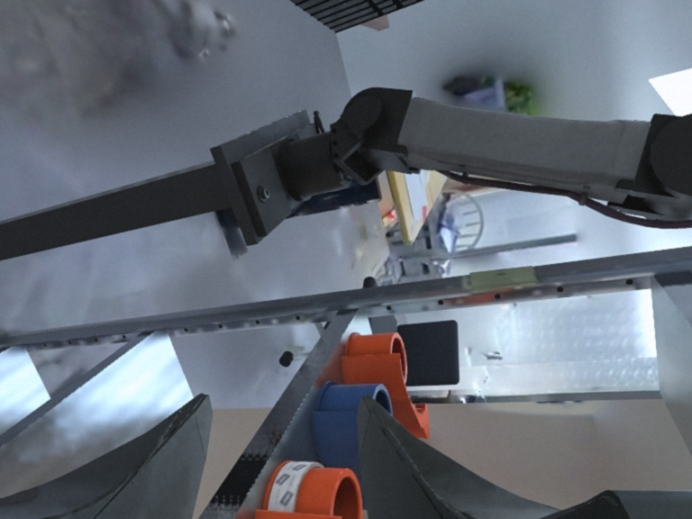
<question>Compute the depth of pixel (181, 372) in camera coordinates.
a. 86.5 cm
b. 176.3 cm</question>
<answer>a.</answer>
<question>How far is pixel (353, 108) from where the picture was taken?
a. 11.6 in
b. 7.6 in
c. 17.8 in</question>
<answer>c.</answer>
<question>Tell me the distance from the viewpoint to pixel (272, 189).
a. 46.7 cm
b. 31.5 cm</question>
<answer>a.</answer>
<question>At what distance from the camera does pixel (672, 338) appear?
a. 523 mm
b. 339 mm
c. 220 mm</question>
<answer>a.</answer>
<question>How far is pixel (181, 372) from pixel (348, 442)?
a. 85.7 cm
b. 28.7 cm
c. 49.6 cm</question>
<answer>c.</answer>
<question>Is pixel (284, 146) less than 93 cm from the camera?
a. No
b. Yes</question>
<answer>b.</answer>
